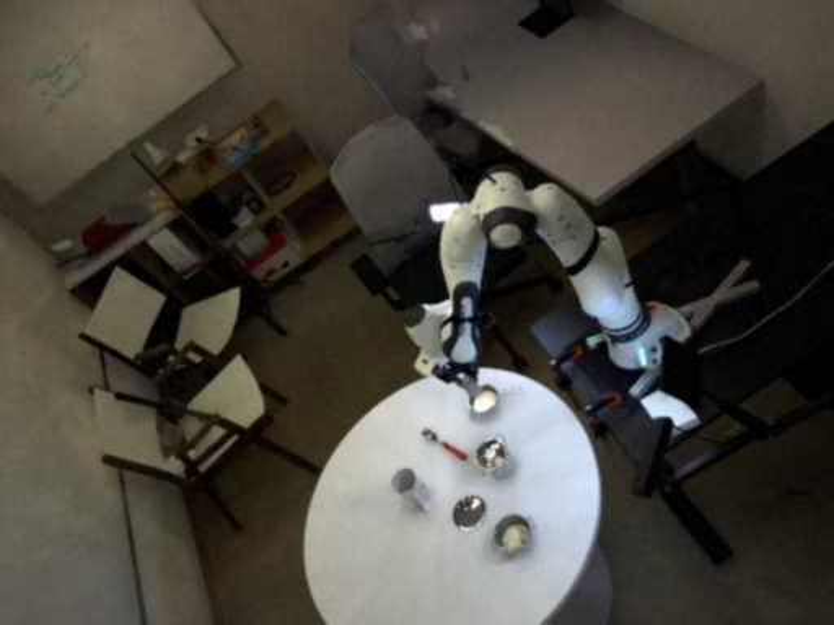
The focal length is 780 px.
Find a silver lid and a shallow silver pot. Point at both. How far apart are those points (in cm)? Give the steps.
Silver lid: pixel (474, 510), depth ≈ 215.6 cm
Shallow silver pot: pixel (510, 533), depth ≈ 207.0 cm
Difference in the image plane ≈ 9.7 cm
Depth difference = 215.6 − 207.0 = 8.6 cm
Straight-line distance = √(difference in the image plane² + depth difference²) = √(9.7² + 8.6²) = 13.0 cm
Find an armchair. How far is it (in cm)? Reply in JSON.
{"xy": [209, 327], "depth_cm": 382.4}
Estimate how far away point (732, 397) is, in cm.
197.9
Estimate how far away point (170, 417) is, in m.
3.529
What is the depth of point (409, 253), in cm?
249.3
